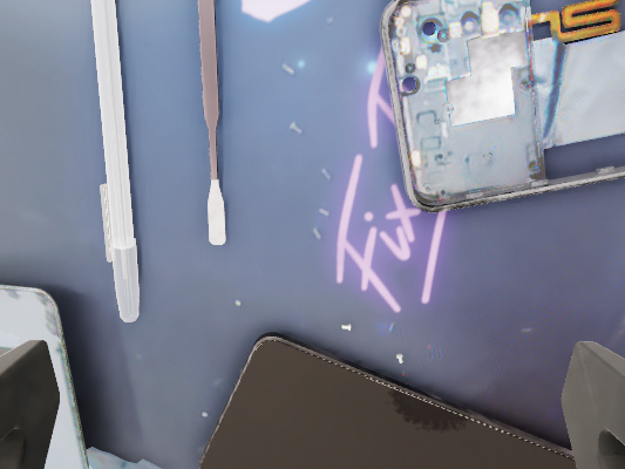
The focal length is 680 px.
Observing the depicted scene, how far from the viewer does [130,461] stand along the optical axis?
0.290 meters

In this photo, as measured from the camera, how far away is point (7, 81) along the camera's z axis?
0.777 feet

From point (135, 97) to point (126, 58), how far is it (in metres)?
0.014

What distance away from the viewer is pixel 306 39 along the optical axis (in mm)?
232

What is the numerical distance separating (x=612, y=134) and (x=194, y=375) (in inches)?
7.21

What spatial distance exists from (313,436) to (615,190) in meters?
0.149

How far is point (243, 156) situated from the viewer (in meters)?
0.246

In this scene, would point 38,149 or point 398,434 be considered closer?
point 38,149

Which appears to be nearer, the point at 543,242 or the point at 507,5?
the point at 507,5

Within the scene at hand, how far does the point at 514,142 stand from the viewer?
0.240 m

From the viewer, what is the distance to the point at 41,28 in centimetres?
23.1

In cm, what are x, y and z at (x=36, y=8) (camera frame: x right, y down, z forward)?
(-9.4, -7.7, 22.9)

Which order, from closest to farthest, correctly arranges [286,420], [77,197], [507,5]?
[507,5]
[77,197]
[286,420]

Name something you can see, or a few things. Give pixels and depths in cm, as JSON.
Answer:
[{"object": "phone midframe", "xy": [475, 69], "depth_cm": 23.2}, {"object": "clear ballpoint pen", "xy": [108, 77], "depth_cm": 22.8}]

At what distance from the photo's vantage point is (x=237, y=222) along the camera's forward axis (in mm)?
254

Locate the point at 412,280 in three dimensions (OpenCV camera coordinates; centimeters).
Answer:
(3.8, 1.8, 26.2)

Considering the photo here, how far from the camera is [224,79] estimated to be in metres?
0.236

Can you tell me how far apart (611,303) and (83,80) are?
214 millimetres
